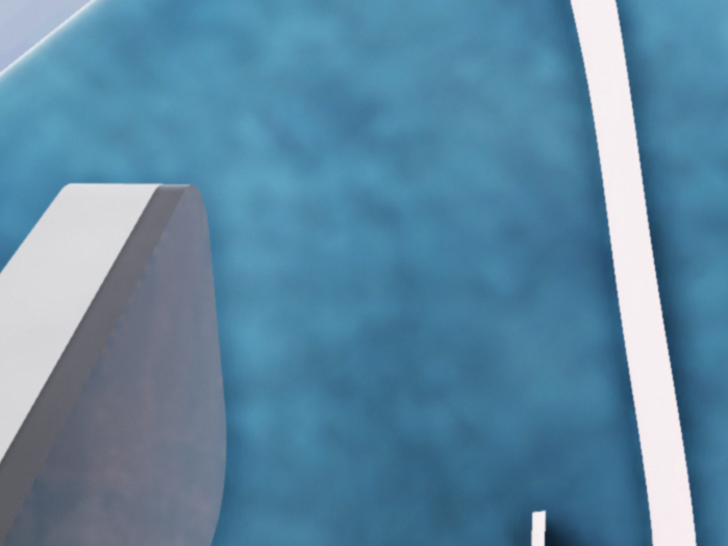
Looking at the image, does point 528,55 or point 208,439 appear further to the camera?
point 528,55

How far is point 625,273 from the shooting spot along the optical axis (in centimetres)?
9.3

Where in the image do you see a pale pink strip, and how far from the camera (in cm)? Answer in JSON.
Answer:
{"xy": [633, 264], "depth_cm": 8.8}

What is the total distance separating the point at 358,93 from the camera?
10.4 centimetres

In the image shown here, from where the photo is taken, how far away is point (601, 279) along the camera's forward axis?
0.100m

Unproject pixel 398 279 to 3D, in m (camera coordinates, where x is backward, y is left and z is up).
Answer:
(-0.101, -0.003, -0.001)

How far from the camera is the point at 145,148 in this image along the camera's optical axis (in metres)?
0.105

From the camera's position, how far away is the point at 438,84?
10.4cm

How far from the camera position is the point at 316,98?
10.5cm

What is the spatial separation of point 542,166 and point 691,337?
18mm

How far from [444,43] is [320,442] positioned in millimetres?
34

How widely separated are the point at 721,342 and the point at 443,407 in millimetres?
22

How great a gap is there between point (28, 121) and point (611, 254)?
1.90 inches

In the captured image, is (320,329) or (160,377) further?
(320,329)

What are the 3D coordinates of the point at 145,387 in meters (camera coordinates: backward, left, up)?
(-0.062, 0.010, -0.005)

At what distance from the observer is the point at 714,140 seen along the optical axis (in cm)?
10.1

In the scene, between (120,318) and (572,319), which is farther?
(572,319)

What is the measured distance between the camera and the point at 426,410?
0.099 meters
